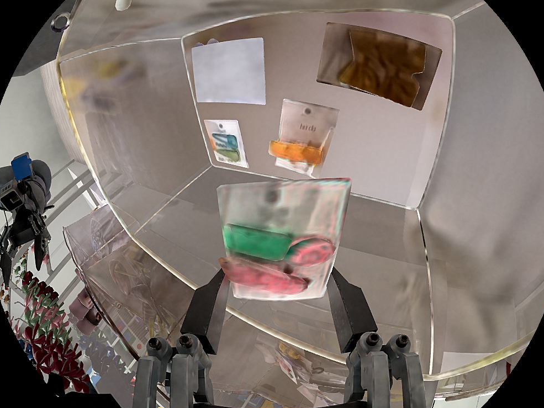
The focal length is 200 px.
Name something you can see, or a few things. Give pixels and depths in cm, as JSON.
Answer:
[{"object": "hair clip card", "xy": [230, 153], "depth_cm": 27.0}, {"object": "hair accessory packet", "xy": [272, 234], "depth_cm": 8.6}]

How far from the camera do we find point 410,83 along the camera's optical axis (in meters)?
0.12

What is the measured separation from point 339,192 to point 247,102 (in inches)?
6.93

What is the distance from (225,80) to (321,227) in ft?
0.66

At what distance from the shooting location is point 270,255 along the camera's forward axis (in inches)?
3.60

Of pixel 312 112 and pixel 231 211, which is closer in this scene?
pixel 231 211

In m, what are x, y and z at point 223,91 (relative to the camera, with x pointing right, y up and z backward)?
(-0.057, 0.132, -0.206)

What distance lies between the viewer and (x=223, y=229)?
0.289 ft

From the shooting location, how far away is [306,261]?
9.0 cm

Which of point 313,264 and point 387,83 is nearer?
point 313,264

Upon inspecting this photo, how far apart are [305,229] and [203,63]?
0.23 meters

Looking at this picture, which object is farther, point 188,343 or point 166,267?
point 166,267

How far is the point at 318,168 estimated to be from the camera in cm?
22.4

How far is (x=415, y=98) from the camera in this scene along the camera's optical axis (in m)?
0.13

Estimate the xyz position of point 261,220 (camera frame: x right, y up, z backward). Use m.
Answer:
(-0.004, -0.007, -0.085)

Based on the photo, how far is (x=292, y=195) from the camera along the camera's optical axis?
7.8 cm

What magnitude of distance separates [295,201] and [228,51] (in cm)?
19.6

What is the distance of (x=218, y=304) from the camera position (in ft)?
0.29
